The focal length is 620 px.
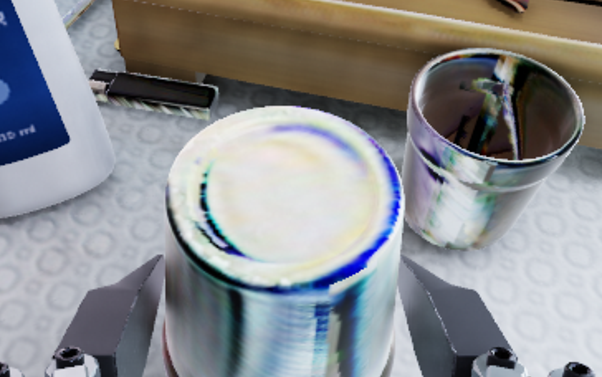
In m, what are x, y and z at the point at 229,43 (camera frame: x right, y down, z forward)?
(-0.039, -0.078, 0.337)

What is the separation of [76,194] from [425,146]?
0.174m

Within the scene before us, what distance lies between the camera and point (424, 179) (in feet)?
0.918

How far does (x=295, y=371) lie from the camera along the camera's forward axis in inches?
5.77

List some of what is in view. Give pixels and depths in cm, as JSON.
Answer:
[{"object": "white spray bottle", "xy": [50, 144], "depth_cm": 28.0}, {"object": "cup", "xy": [478, 187], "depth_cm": 26.2}, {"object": "black lighter", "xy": [176, 91], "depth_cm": 35.8}]

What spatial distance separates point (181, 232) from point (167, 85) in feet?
0.806

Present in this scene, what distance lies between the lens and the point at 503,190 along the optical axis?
26.3 cm

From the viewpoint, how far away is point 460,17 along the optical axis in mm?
323

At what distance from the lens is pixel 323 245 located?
134mm

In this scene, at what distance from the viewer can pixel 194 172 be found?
0.471 feet

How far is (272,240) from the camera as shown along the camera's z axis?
13.4 centimetres

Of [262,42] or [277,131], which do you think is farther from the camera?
[262,42]

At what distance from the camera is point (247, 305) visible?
0.129 metres

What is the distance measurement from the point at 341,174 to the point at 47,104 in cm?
17.1

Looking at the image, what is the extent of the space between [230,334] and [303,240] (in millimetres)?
28

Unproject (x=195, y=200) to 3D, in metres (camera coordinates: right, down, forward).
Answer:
(-0.024, 0.003, 0.139)

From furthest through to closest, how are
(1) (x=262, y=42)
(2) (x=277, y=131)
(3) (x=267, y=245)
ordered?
1. (1) (x=262, y=42)
2. (2) (x=277, y=131)
3. (3) (x=267, y=245)

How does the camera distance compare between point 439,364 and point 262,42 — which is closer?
point 439,364
